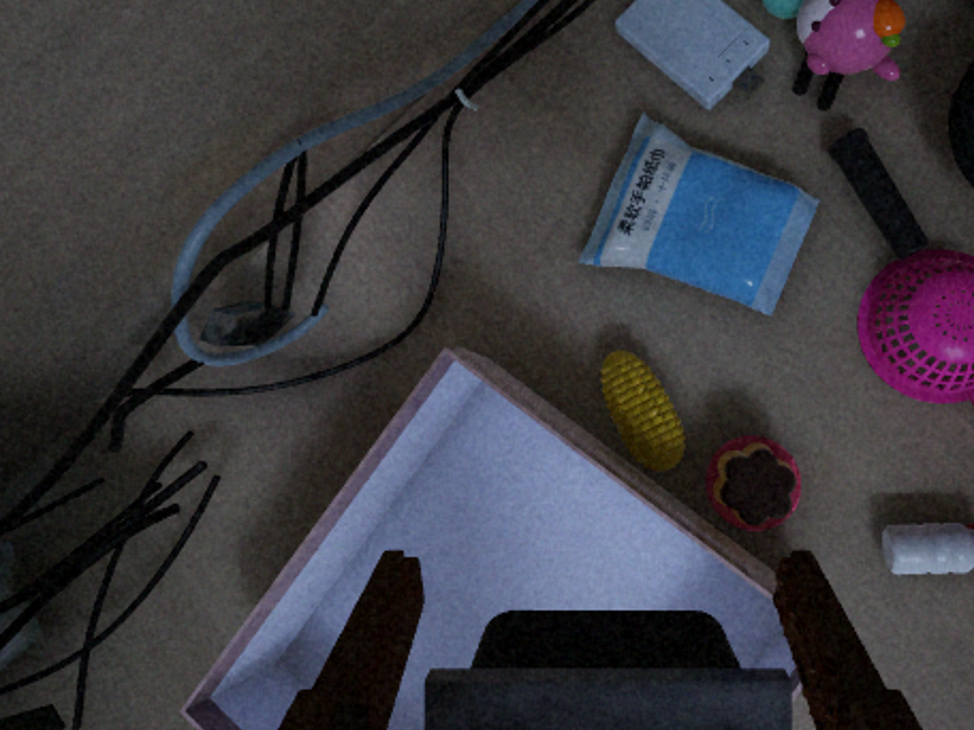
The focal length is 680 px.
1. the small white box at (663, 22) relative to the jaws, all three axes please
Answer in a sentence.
Getting the fingertips onto the small white box at (663, 22) requires moving 3.7 cm right, 10.9 cm up and 29.4 cm forward.
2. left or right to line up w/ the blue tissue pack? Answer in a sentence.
Measured against the claw, the blue tissue pack lies right.
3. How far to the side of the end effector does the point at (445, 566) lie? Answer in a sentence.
The left/right gap between the gripper fingers and the point at (445, 566) measures 7.7 cm left.
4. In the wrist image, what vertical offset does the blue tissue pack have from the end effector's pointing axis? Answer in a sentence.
Viewed through the wrist-mounted camera, the blue tissue pack is displaced vertically from the gripper's boresight by 1.3 cm up.
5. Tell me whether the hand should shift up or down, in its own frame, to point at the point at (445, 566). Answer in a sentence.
For pointing at the point at (445, 566), the required vertical shift in the gripper's frame is down.
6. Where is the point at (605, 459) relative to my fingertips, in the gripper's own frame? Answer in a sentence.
Measured from the fingertips in the end effector's frame, the point at (605, 459) lies 0.5 cm right, 6.6 cm down and 14.2 cm forward.
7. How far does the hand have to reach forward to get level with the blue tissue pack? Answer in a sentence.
The axial distance from the jaws to the blue tissue pack is 21.0 cm.
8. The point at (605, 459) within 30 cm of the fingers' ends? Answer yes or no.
yes
